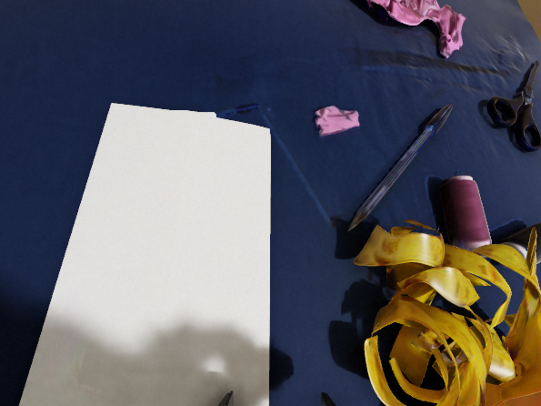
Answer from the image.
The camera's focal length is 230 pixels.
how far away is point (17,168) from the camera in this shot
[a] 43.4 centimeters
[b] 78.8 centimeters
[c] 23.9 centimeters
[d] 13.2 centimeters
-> [d]
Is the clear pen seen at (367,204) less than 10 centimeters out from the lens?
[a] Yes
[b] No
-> [b]
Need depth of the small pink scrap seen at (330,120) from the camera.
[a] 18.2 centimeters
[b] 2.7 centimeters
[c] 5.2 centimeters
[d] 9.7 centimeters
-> [a]
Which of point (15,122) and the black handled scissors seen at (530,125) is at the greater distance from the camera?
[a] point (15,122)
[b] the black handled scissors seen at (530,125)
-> [b]
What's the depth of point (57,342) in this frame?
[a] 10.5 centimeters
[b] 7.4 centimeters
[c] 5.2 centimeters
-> [a]
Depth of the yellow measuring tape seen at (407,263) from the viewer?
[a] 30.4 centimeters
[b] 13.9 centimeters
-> [b]
